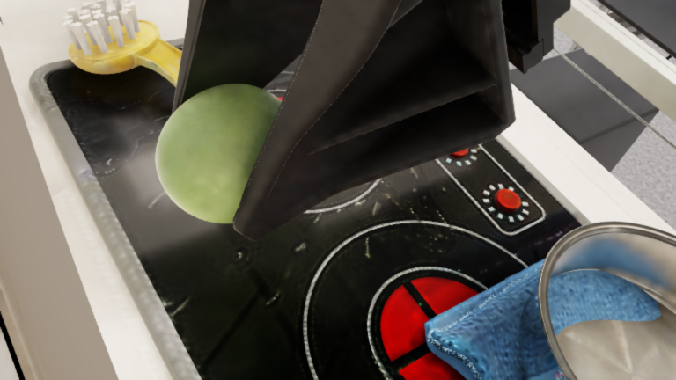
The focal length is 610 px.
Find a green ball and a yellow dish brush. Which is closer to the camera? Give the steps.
Green ball: at (238, 122), depth ≈ 15.9 cm
Yellow dish brush: at (143, 45), depth ≈ 26.8 cm
Depths: 15.9 < 26.8
Closer: green ball
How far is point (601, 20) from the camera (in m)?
0.424
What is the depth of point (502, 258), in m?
0.257
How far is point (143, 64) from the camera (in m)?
0.267
